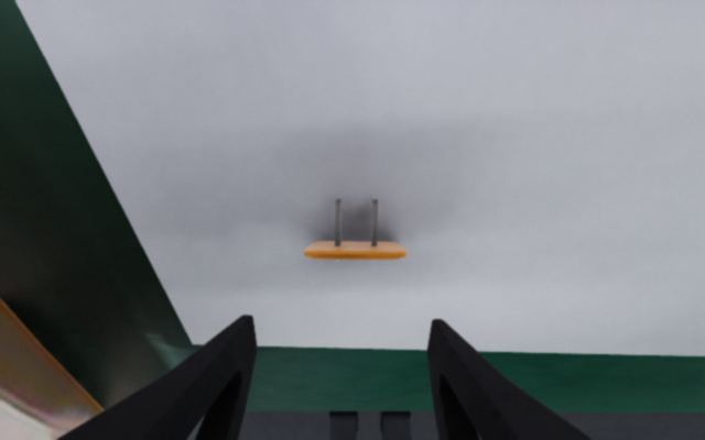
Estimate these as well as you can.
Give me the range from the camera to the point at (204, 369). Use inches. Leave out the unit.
2.8

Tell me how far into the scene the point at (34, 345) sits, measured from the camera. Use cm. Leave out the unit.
18.1

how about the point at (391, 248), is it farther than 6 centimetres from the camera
Yes.

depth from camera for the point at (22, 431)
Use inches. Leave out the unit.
6.9

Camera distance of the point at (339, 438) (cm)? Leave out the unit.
60.0

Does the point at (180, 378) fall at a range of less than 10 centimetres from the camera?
Yes.

